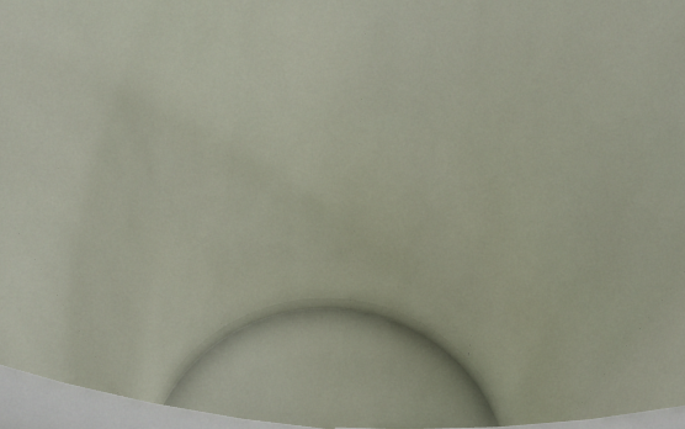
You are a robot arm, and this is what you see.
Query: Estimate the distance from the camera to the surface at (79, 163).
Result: around 105 millimetres
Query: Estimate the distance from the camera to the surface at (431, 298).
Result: around 145 millimetres
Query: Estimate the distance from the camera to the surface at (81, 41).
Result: around 97 millimetres
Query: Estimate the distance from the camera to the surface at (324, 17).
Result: around 110 millimetres
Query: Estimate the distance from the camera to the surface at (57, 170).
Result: around 102 millimetres
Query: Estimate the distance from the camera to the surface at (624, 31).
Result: around 91 millimetres
